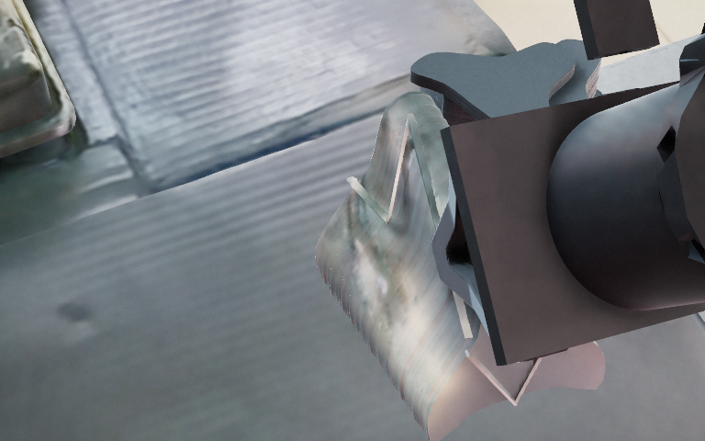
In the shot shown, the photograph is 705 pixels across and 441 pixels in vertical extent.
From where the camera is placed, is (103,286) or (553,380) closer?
(553,380)

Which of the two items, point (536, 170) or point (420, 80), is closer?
point (536, 170)

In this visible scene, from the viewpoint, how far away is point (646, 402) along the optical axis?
0.682 metres

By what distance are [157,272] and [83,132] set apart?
0.100 meters

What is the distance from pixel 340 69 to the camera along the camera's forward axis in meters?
0.814

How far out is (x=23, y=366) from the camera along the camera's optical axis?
704 millimetres

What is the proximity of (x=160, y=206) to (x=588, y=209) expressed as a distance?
38.2 centimetres

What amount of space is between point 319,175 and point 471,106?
0.112 meters

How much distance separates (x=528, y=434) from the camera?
0.674 meters

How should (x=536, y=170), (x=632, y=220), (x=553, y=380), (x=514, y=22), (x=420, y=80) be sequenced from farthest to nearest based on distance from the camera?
(x=514, y=22), (x=420, y=80), (x=553, y=380), (x=536, y=170), (x=632, y=220)

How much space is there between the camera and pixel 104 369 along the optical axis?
702 millimetres

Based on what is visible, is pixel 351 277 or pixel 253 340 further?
pixel 253 340

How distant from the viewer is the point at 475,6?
33.19 inches

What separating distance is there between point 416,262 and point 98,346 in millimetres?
224

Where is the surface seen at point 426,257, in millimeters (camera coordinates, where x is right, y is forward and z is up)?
(25, 533, -13)

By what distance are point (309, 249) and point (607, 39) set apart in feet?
1.088

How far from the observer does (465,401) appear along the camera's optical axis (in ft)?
1.734

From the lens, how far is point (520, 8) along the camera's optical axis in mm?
1902

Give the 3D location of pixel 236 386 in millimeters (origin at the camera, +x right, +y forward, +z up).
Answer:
(-51, 694, -73)

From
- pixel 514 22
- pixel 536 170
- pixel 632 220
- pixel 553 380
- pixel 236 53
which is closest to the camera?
pixel 632 220

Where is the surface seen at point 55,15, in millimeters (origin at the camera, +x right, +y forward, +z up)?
(-159, 847, 110)

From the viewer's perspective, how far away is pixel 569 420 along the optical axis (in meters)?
0.678

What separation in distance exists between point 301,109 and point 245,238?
85 millimetres
